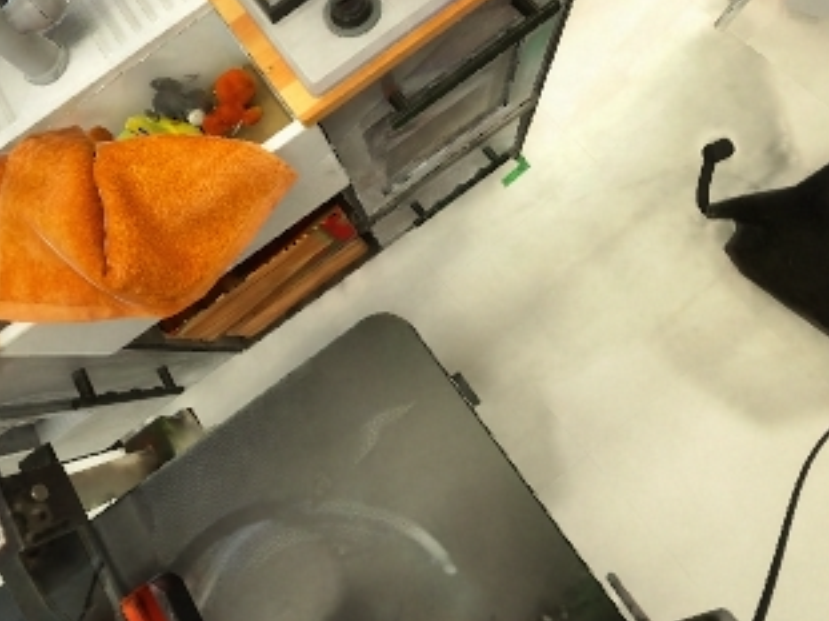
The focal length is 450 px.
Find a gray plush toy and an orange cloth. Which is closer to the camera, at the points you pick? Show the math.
Gray plush toy: pixel (171, 102), depth ~ 46.0 cm
Orange cloth: pixel (126, 246), depth ~ 35.3 cm
Comparison: 35.3 < 46.0
Closer: orange cloth
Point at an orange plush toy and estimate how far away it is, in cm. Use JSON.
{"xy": [230, 97], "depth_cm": 46.3}
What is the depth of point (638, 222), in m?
0.88
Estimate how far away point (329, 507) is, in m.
0.19
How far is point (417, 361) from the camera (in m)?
0.19
